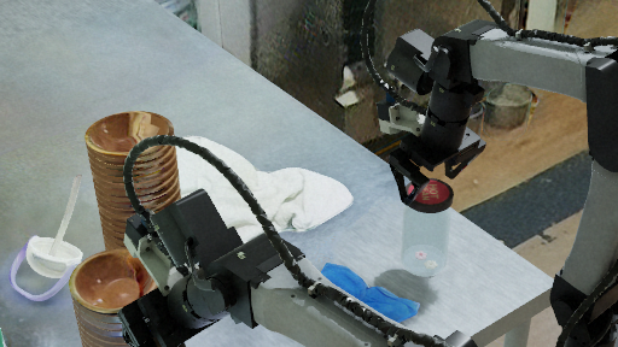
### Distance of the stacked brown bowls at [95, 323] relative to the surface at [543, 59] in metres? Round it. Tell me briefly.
Around 0.6 meters.

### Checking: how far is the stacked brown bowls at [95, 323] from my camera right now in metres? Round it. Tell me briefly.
The stacked brown bowls at [95, 323] sits about 1.3 meters away.

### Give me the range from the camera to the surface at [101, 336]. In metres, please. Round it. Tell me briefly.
Approximately 1.3 meters.

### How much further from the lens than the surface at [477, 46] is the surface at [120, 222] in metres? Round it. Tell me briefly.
Around 0.2 meters, I think.

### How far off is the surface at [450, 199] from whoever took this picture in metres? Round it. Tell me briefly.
About 1.5 meters from the camera.

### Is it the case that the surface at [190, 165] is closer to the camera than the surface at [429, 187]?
No

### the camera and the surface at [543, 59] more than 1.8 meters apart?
No

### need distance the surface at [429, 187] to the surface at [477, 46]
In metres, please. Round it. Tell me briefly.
I get 0.3 meters.

